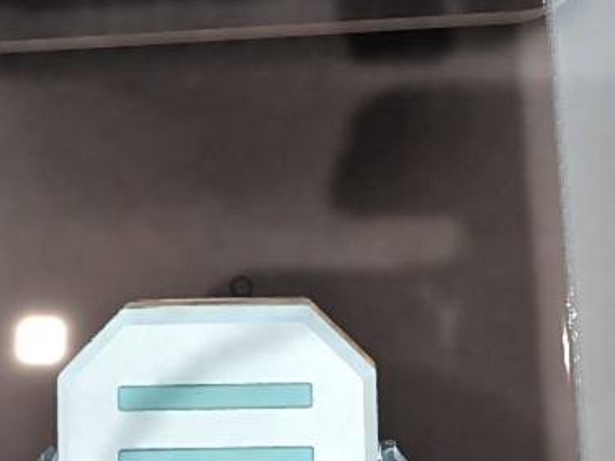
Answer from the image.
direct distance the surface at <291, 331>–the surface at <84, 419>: 0.029 meters
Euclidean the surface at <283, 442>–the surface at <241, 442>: 0.005 meters
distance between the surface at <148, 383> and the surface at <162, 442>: 0.008 meters
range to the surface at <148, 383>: 0.093 meters
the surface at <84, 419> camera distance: 0.092 meters
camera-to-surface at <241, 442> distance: 0.093 meters
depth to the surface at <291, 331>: 0.094 meters
